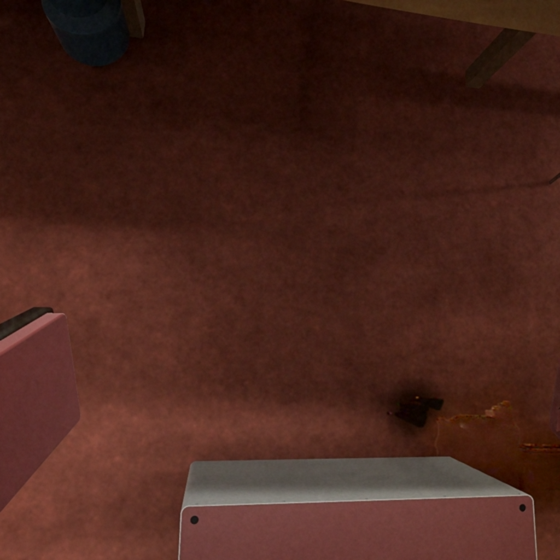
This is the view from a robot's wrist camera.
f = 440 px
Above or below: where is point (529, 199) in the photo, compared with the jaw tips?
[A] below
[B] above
[B]
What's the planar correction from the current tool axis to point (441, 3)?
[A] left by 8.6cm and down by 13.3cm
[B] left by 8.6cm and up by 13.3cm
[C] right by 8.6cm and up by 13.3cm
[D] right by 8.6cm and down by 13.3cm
[C]
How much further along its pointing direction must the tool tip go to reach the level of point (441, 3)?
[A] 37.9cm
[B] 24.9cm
[B]
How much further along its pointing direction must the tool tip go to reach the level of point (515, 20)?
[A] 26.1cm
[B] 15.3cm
[A]
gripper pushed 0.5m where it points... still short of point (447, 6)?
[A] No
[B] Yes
[A]
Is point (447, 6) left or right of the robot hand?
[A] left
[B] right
[B]
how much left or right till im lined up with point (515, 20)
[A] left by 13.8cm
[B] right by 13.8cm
[B]
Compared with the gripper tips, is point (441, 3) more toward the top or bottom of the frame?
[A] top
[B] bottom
[A]
